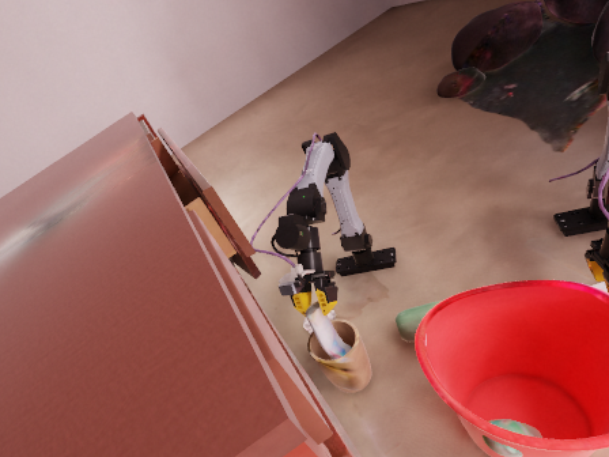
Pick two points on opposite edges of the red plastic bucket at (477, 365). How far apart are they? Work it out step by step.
True size ≈ 28.6 cm
Edges: (512, 281), (592, 452)
Size in pixels = √((592 − 512)² + (452 − 281)²) = 189 px
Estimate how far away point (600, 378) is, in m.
0.619
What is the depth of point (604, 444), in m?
0.426
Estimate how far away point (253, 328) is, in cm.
23.0
